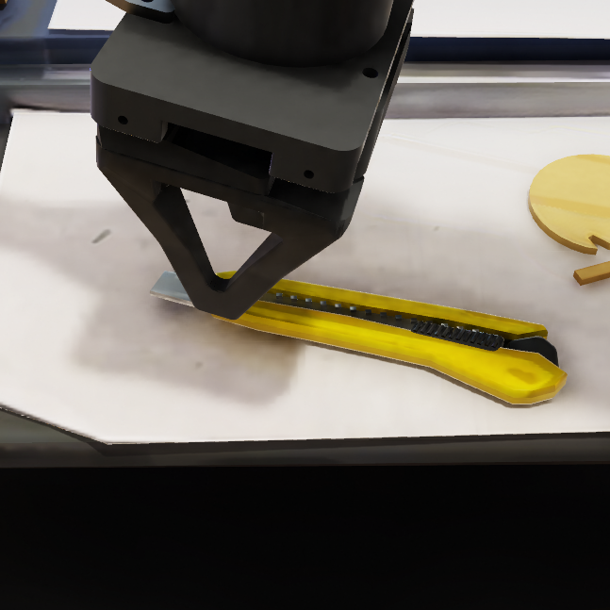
Looking at the surface at column 282, row 436 and the surface at column 241, row 566, what sits nearer the lens is the surface at column 282, row 436.
Looking through the camera, the yellow utility knife at column 526, row 362 is about 33 cm away.
Measured from the camera, the surface at column 508, row 197 sits behind the surface at column 355, row 120 by 16 cm.
The 3D distance between the surface at column 241, row 176 and the yellow utility knife at column 526, row 362 comes to 12 cm.
